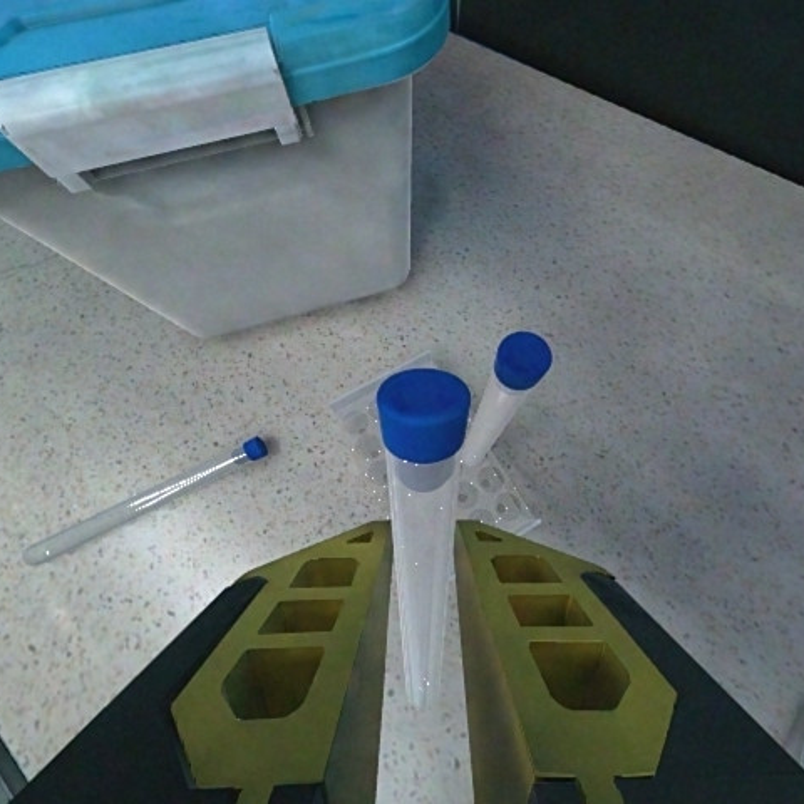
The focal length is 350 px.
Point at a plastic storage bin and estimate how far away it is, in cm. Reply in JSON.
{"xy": [168, 131], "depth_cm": 13.0}
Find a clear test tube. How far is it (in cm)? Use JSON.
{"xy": [417, 592], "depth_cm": 8.6}
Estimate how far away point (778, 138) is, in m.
0.330
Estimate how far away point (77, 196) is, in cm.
15.8
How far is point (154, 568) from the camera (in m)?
0.237
